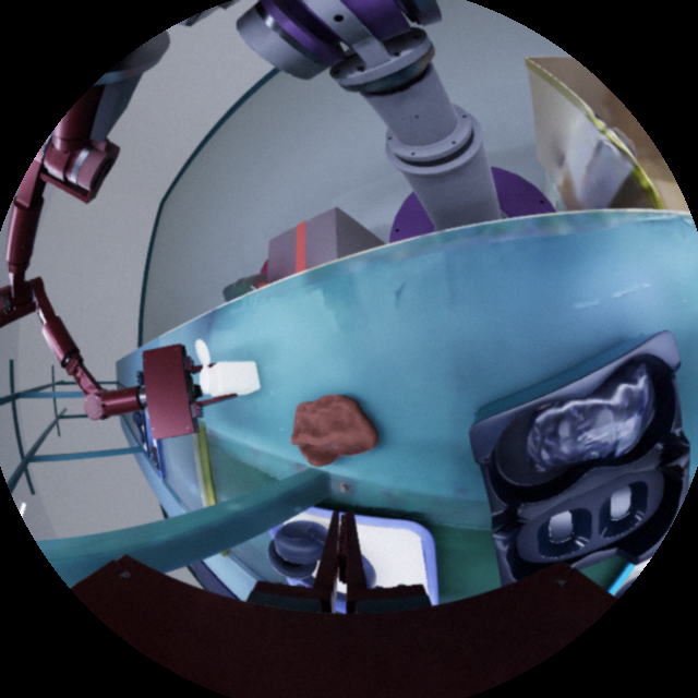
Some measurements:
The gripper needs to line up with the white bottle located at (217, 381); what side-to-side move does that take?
8.4 in left
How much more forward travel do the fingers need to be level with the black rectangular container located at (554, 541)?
0.9 in
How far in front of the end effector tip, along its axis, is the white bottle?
9.4 in
